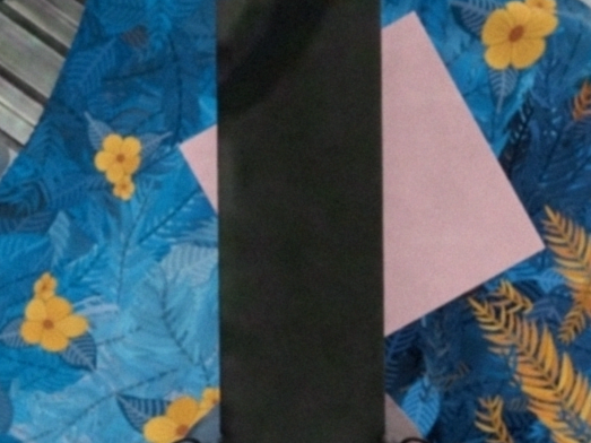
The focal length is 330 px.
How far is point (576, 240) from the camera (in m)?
0.246
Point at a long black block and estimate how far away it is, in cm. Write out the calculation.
Location: (326, 71)
Endpoints: (218, 275), (383, 274)
Apparent span = sqrt((383 - 218)**2 + (275 - 274)**2) = 165 px
Physical span ~ 4.7 cm
Distance = focal length * physical span / apparent span = 330 * 4.7 / 165 = 9.4 cm
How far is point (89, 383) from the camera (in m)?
0.248
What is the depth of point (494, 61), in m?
0.244
